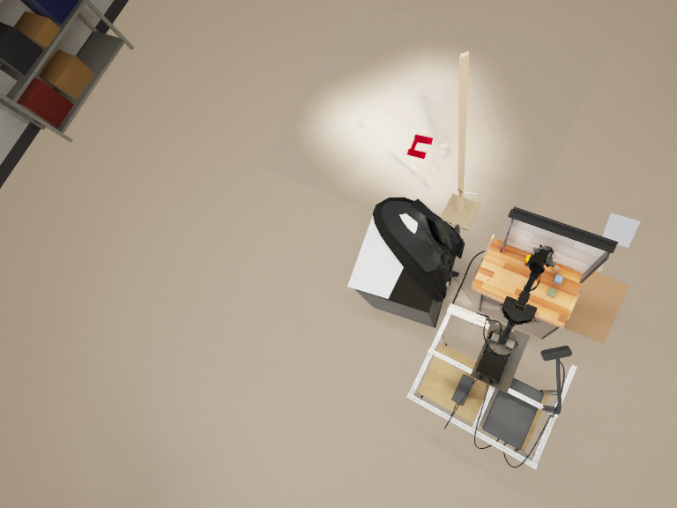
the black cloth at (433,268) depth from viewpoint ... 6 ft
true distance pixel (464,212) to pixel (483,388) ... 3 ft
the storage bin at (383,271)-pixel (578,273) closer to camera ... pixel (578,273)
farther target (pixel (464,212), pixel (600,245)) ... pixel (464,212)
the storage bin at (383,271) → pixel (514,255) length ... 2 ft
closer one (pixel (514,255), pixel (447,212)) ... pixel (514,255)
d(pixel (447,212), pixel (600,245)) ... 4 ft
